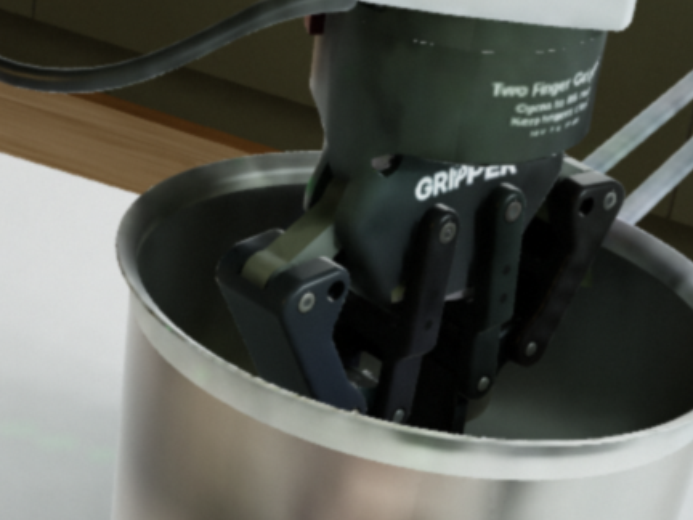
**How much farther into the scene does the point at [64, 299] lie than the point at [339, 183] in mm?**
about 229 mm

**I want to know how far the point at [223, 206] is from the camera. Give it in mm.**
about 709 mm

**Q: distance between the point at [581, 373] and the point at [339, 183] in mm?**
about 142 mm

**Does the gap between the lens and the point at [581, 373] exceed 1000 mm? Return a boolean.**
false

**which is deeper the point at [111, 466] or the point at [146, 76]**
the point at [111, 466]

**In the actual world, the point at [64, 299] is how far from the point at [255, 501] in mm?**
about 262 mm

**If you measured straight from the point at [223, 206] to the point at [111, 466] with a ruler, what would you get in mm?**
about 99 mm

